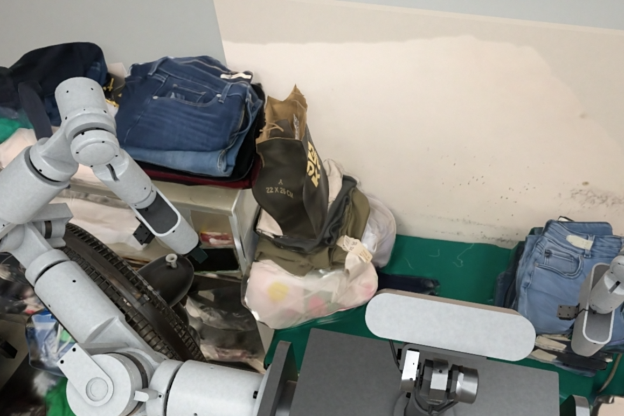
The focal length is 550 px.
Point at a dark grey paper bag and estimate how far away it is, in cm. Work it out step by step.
Location: (297, 175)
Edge pixels: (266, 102), (305, 238)
Apparent span = √((305 − 266)² + (238 − 102)²) = 141 px
Real span ≈ 32.3 cm
Distance from the camera = focal length × real span ÷ apparent span = 550 × 32.3 ÷ 141 = 126.0 cm
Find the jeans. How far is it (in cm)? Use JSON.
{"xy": [165, 102], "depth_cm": 113.5}
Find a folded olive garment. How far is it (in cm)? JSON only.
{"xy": [305, 265], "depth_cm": 129.0}
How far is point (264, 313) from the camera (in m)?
1.33
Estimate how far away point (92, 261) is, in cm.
94.3
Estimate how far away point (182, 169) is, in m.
1.12
